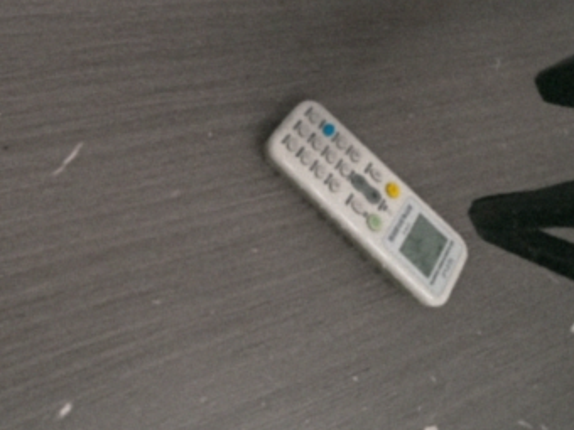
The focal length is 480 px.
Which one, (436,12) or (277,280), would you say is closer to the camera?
(277,280)

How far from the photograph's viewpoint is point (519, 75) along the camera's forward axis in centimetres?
42.3

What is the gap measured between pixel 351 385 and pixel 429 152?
0.527 feet

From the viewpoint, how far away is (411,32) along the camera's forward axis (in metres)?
0.379

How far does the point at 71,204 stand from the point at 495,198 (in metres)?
0.184

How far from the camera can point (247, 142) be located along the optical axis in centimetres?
29.0

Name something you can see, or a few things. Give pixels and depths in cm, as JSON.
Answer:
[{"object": "remote control", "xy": [346, 177], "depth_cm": 29.1}]

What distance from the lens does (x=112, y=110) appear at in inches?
9.90

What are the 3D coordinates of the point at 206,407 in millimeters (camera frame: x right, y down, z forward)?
(-42, 90, 251)

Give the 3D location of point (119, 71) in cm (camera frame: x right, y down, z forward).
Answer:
(-9.8, -8.3, 25.7)

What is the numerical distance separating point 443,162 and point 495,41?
0.137 metres

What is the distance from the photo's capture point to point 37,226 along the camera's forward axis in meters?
0.223

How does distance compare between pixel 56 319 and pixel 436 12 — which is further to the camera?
pixel 436 12

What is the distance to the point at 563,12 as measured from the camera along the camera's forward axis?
47.4 centimetres

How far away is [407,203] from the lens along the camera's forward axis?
1.012ft

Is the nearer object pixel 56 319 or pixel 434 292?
pixel 56 319

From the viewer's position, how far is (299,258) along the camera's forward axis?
0.292 m

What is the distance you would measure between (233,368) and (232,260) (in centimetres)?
5.2
